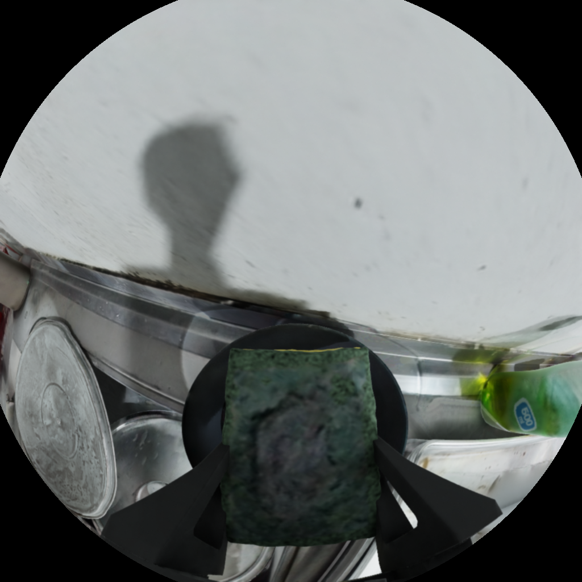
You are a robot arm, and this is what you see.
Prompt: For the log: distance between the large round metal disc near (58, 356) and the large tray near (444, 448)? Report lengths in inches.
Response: 19.0 in.

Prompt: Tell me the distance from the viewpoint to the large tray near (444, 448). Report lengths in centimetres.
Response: 11.3 cm.

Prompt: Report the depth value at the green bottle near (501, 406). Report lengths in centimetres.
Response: 11.9 cm.

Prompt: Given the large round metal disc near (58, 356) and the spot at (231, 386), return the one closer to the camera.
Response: The spot at (231, 386).

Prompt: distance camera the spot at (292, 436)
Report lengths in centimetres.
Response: 7.9 cm.

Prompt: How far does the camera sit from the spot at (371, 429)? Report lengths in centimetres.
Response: 7.9 cm.

